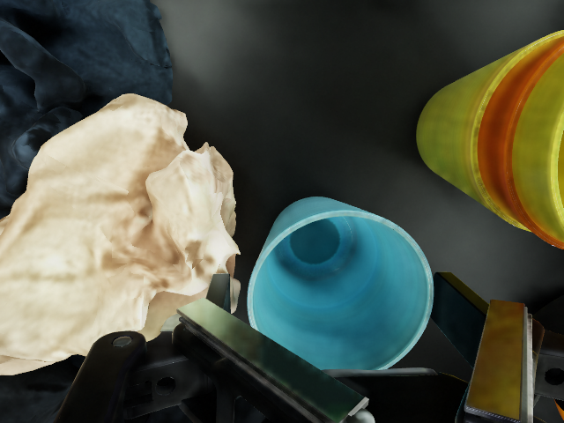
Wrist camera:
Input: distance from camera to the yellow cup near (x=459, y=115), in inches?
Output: Its depth is about 6.1 in.
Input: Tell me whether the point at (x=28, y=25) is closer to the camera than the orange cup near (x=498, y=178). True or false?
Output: false
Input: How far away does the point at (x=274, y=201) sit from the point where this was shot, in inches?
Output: 9.0 in or so.
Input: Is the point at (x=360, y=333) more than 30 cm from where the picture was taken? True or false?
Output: false
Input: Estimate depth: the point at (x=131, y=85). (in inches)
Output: Around 8.1 in.
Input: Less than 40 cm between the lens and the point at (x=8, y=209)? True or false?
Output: true
